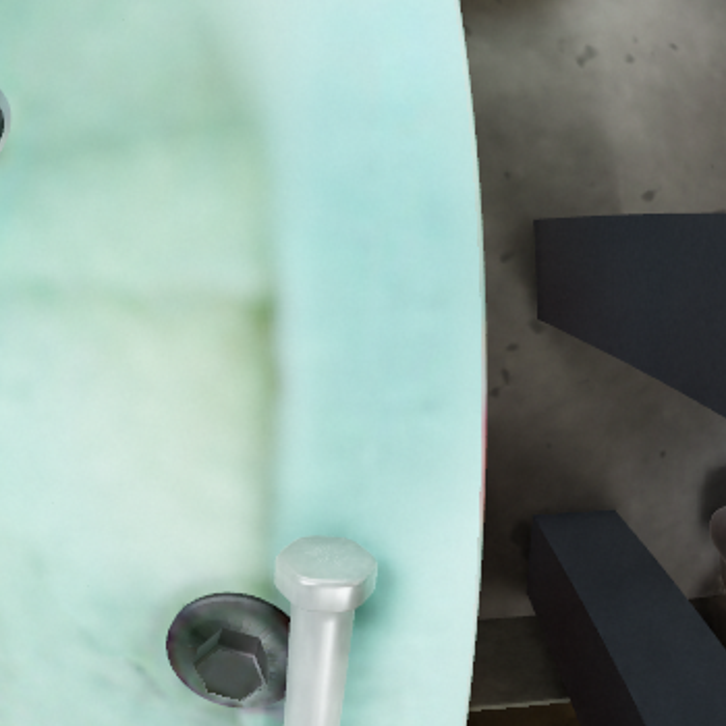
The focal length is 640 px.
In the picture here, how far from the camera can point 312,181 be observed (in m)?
0.11

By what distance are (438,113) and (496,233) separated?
0.79 m

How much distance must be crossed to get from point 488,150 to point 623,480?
531 mm

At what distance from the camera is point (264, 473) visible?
11.7 cm

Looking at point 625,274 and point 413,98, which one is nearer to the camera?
point 413,98

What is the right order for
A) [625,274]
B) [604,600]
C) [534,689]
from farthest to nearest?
[534,689] > [604,600] > [625,274]

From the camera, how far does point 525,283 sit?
881 millimetres

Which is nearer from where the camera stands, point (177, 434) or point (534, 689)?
point (177, 434)

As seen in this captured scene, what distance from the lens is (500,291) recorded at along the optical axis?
882 millimetres

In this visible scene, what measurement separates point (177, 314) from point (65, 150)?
3.8cm

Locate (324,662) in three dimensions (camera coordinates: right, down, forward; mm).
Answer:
(-6, 56, 110)

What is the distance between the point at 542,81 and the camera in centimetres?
82.5

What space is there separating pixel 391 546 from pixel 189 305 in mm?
60

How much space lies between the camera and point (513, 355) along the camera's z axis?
0.90 meters

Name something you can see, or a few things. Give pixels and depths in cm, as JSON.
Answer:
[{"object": "round bolt", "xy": [220, 664], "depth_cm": 11.6}]

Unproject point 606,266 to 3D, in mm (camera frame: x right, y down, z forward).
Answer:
(248, -104, 616)

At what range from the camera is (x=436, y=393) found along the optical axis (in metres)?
0.12

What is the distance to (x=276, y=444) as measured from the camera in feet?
0.38
